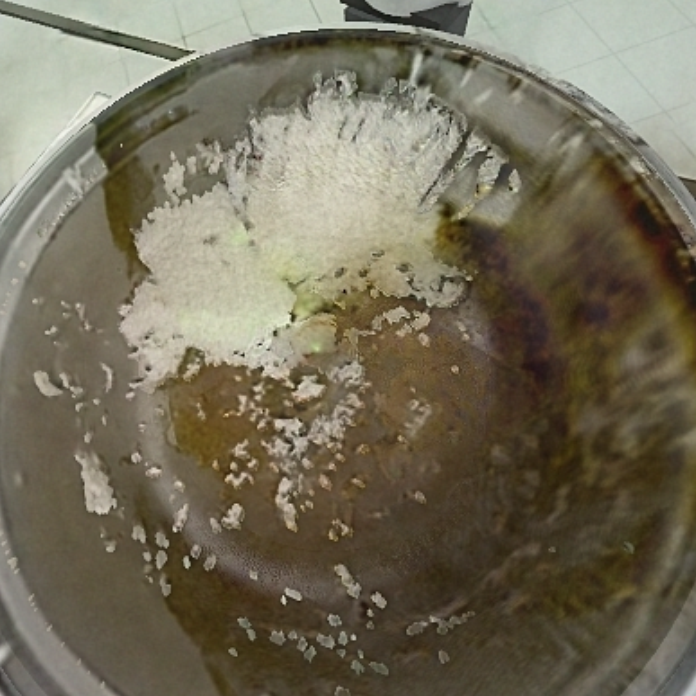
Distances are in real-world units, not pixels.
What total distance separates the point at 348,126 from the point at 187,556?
0.411 m

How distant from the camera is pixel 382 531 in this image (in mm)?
390

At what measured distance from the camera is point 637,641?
21.3 cm

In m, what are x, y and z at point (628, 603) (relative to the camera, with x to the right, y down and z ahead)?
(0.128, 0.117, 0.230)

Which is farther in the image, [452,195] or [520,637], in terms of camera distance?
[452,195]

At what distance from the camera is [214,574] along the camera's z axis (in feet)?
1.194

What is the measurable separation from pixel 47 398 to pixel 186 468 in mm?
147

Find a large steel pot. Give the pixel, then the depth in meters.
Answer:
[365, 331], 0.427 meters

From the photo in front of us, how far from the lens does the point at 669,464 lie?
0.249 meters

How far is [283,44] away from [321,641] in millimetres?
451

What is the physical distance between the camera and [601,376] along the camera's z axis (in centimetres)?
32.0

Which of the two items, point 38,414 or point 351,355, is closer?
point 38,414

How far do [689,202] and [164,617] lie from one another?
0.426 metres

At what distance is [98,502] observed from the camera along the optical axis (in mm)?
317

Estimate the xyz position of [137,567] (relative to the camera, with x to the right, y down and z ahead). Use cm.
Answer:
(-16.9, 16.3, 31.4)

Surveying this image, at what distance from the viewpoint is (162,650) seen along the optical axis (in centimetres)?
26.5

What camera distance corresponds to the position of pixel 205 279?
16.83 inches

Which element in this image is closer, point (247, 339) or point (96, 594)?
point (96, 594)
